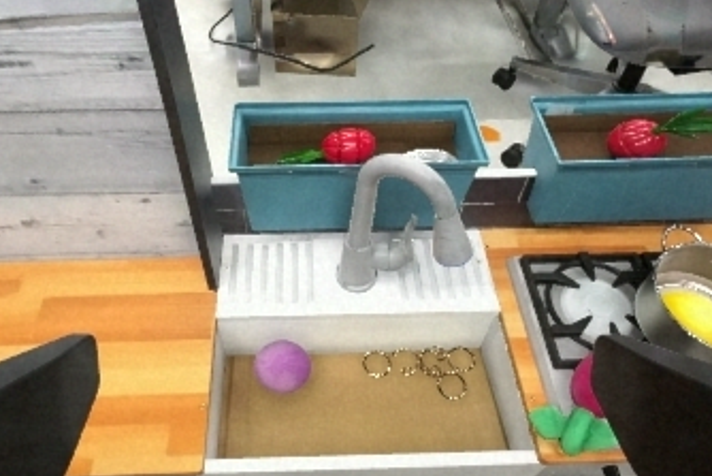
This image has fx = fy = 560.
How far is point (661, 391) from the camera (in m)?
0.078
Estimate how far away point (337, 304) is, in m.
0.642
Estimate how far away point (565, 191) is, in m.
0.601
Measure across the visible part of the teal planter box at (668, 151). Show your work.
Real size ~ 14.4 cm
Edge pixels: (667, 94), (671, 219)
Size in the image = sqrt((671 - 667)**2 + (219 - 94)**2) = 125 px
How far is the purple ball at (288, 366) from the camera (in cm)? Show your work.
Real size ~ 6.8 cm
Edge pixels: (253, 366), (311, 366)
Size in the image = 311 - 253 = 58 px
Distance = focal length * real size / size in the image = 560 * 6.8 / 58 = 65.7 cm
